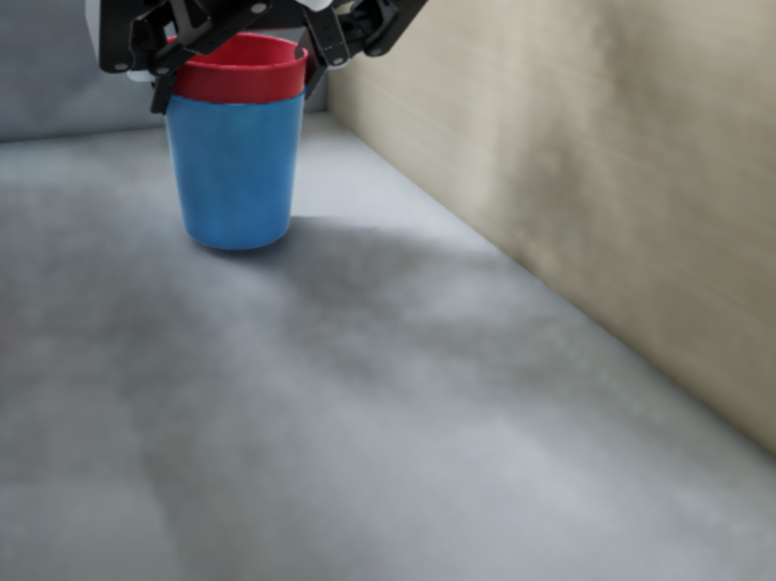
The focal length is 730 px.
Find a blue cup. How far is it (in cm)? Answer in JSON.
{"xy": [251, 166], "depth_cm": 35.4}
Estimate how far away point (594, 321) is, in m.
0.346
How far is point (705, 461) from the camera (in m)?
0.268
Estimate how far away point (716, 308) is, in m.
0.282
